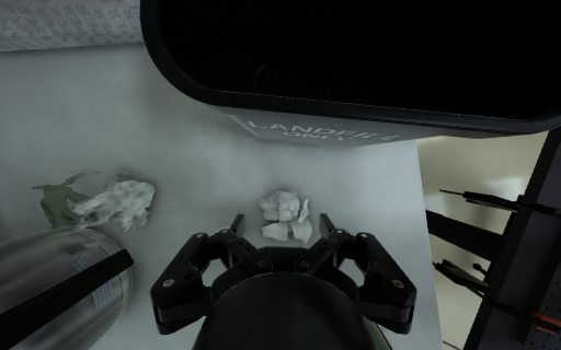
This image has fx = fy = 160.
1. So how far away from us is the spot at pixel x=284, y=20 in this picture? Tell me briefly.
Close to 158mm.
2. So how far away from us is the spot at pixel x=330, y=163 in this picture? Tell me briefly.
About 232mm.
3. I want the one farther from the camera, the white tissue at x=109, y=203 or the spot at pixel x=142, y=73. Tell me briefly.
Looks like the spot at pixel x=142, y=73.
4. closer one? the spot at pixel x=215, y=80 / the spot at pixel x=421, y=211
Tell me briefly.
It looks like the spot at pixel x=215, y=80 is nearer.
